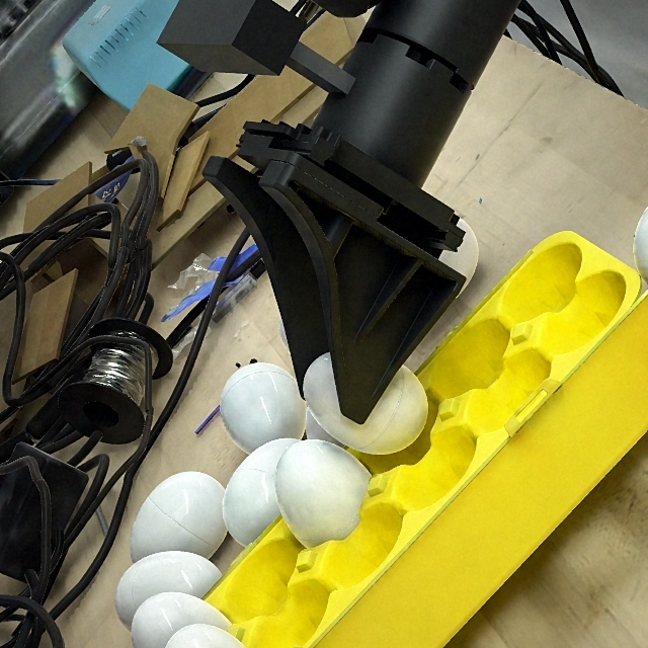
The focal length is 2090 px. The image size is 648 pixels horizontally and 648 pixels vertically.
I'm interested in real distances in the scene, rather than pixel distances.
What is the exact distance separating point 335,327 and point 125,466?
30.4 centimetres

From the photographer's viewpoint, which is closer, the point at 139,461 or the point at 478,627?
the point at 478,627

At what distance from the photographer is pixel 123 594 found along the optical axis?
1030 mm

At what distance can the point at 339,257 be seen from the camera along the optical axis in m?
0.91

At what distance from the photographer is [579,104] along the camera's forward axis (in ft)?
3.69

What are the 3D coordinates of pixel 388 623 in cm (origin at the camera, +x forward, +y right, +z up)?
(79.4, 2.4, -11.4)

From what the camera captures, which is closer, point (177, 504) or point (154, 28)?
point (177, 504)

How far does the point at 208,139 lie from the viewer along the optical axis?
1389 millimetres

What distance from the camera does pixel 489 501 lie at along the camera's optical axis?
2.602 feet

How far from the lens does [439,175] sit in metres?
1.19

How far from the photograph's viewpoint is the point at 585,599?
2.731 feet

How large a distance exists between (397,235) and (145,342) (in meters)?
0.36

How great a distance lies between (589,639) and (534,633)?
0.112 ft

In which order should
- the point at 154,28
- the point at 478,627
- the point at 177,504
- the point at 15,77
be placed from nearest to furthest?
the point at 478,627 → the point at 177,504 → the point at 154,28 → the point at 15,77

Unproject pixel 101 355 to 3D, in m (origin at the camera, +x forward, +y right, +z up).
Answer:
(1.254, -0.134, -0.019)

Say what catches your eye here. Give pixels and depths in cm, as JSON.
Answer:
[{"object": "white egg", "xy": [315, 512], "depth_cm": 93.8}, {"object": "light brown rectangular board", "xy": [185, 161], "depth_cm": 139.3}]

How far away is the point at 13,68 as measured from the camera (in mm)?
1719

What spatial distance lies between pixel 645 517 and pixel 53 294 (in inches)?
25.06
